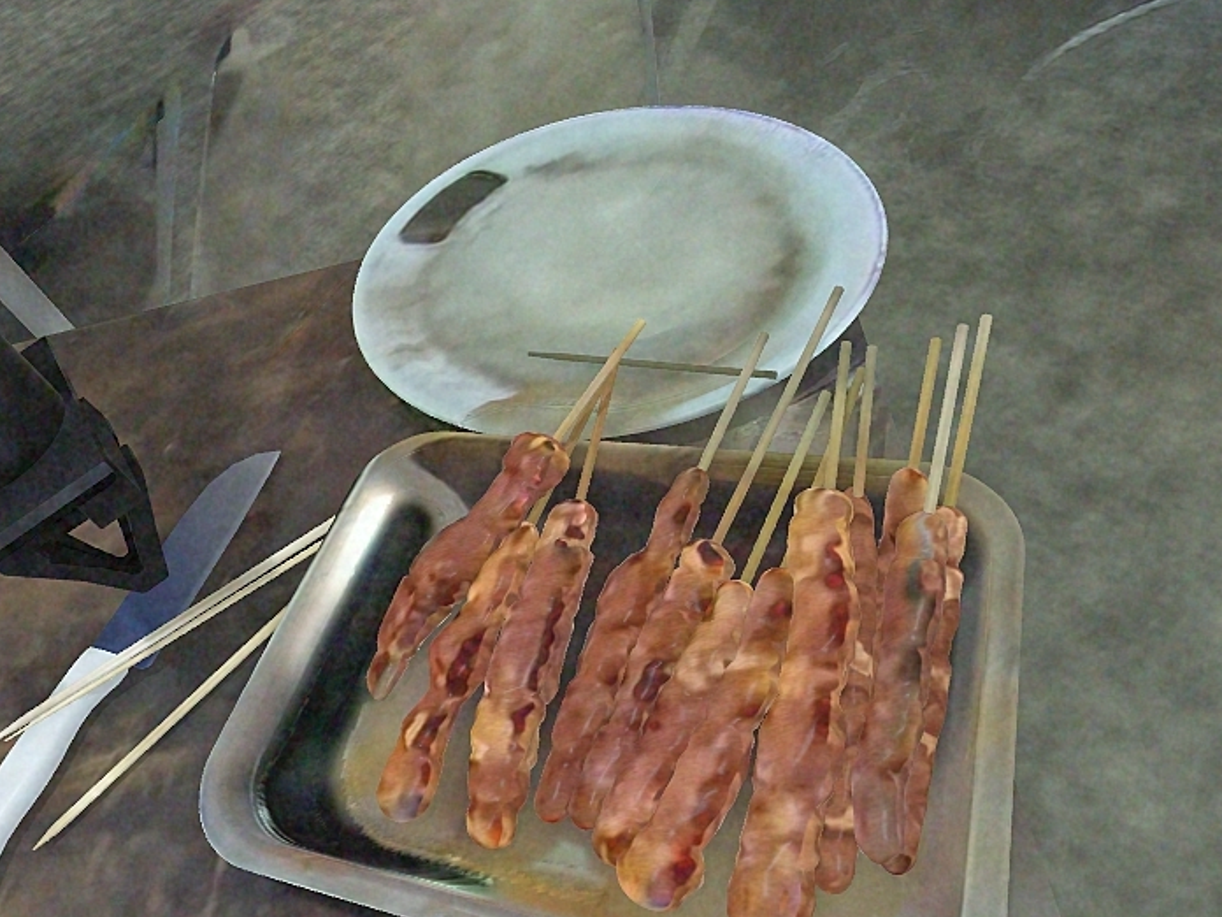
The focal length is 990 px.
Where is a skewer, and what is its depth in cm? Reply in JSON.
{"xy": [190, 701], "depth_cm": 47.0}
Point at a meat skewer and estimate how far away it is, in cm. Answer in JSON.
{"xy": [495, 517], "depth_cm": 42.9}
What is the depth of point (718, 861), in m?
0.36
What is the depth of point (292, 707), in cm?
42.9
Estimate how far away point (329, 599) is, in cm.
45.1
